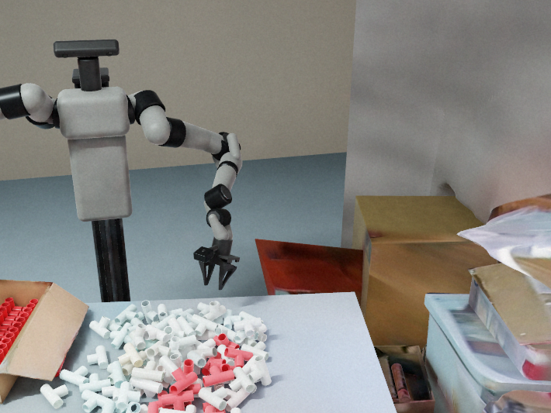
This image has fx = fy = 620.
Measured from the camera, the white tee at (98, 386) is 1.5 m away.
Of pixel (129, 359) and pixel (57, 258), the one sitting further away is pixel (57, 258).
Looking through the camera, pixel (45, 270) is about 3.2 m away.
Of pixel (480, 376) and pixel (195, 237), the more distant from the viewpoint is pixel (195, 237).
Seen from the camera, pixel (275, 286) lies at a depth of 2.4 m.
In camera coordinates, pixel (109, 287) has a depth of 2.2 m.
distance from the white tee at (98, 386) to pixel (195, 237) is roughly 2.1 m
